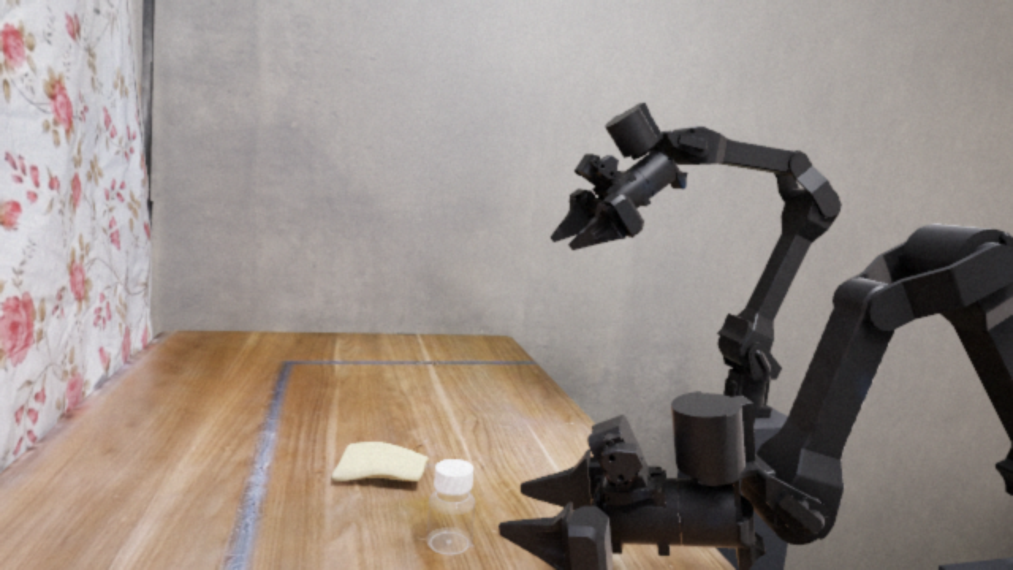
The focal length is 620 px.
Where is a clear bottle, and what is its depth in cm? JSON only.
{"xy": [448, 524], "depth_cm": 59.3}
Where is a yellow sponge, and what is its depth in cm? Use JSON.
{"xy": [374, 466], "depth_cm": 75.4}
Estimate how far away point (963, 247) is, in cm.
49.9
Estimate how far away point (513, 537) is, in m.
0.550
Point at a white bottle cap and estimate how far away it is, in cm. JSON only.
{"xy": [447, 482], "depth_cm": 59.2}
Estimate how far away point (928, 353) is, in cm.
176.5
